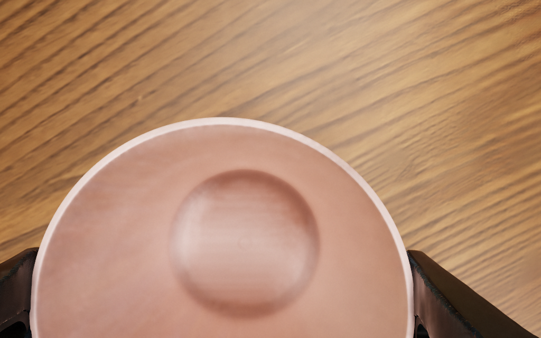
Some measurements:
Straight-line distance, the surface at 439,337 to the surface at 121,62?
0.167 metres

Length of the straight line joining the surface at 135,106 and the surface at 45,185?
0.049 metres

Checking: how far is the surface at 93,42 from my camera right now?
0.202 metres

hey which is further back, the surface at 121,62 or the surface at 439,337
The surface at 121,62

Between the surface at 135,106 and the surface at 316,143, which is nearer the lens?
The surface at 316,143

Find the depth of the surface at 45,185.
0.201 metres

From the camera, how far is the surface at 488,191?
0.202 metres

